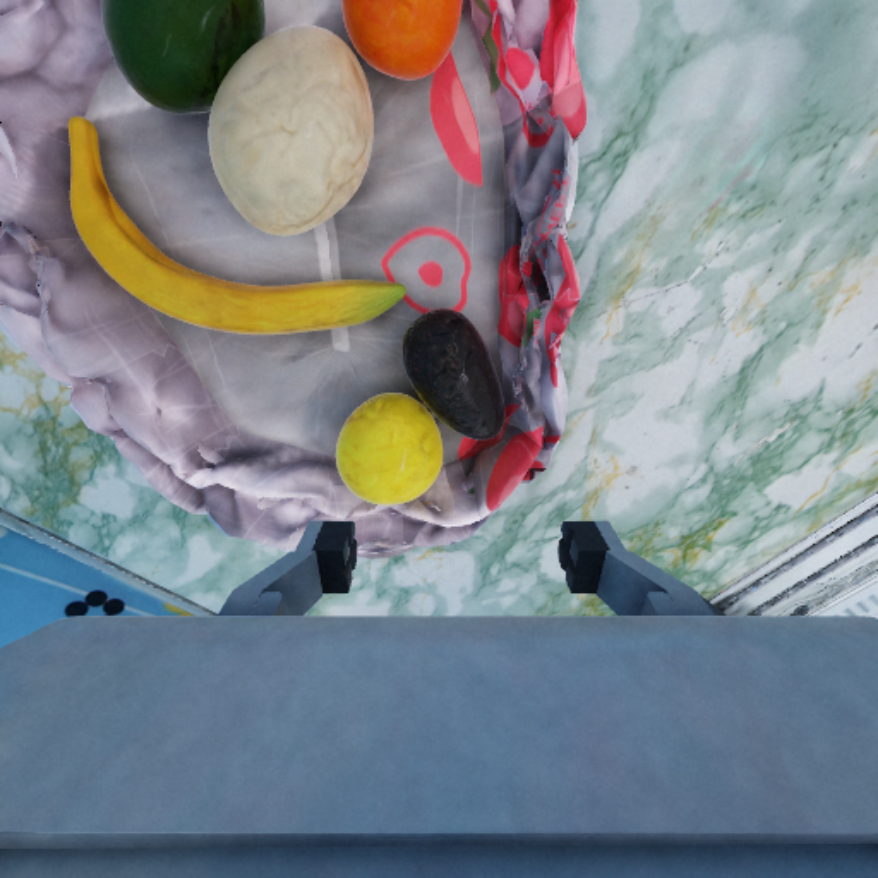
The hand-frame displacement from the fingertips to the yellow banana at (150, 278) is 7in to the left, 3in up and 5in forward.
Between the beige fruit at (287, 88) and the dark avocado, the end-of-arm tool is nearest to the dark avocado.
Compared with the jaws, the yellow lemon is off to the left.
